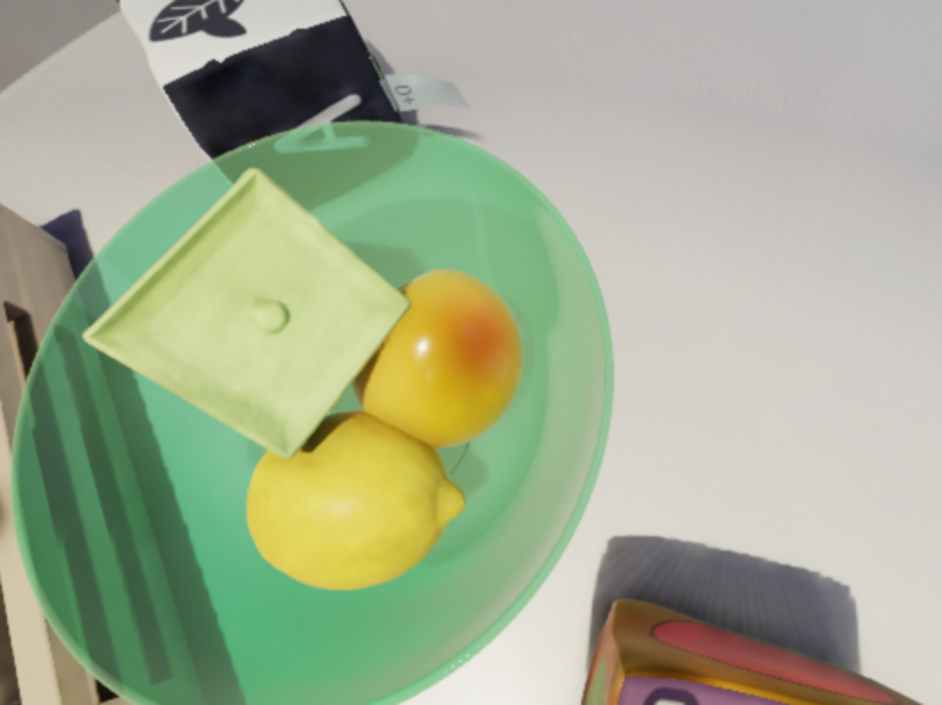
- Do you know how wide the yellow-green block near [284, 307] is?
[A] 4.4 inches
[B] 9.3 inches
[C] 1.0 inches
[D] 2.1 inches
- D
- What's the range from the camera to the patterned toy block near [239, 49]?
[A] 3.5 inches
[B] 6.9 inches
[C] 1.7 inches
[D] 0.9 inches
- B
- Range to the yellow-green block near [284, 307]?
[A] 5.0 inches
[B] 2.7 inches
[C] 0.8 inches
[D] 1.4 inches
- A
